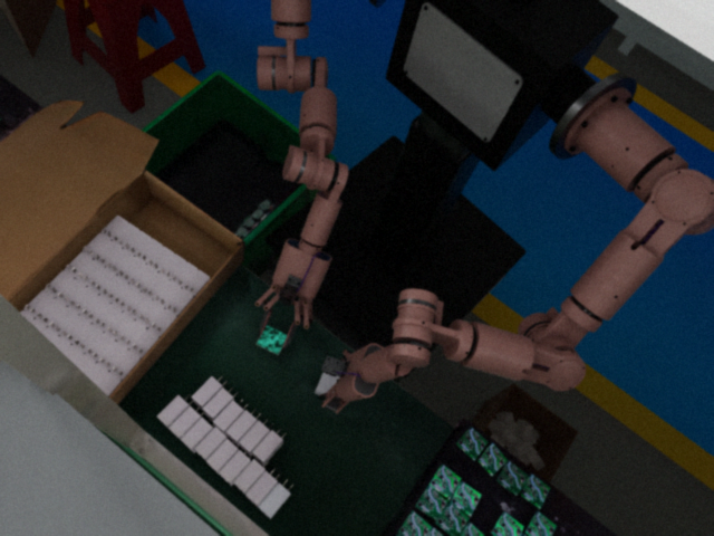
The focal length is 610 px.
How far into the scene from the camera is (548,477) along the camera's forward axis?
1.685m

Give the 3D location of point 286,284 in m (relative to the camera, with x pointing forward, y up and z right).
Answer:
(1.106, -0.029, -0.128)

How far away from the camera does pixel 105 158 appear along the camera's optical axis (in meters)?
1.240

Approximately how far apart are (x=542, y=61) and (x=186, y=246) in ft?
2.475

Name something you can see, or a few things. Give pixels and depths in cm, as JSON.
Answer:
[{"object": "green circuit board", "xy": [270, 334], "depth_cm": 116.6}, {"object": "red plastic stool", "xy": [118, 28], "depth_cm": 197.6}]

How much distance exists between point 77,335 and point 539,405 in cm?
124.7

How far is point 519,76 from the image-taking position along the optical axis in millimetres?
976

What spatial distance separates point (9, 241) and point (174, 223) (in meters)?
0.301

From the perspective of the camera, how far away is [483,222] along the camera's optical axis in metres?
1.902

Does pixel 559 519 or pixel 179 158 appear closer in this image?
pixel 559 519

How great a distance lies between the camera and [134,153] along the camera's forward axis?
1239 millimetres

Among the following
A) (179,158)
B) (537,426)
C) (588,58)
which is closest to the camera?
(588,58)

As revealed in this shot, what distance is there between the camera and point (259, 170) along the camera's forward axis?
2129 mm

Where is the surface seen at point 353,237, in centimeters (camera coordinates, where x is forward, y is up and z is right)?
(181.7, 9.1, -1.2)

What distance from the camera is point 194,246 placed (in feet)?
4.105

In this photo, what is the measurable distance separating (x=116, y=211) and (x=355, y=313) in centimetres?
73.9

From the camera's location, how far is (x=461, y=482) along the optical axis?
3.665 feet
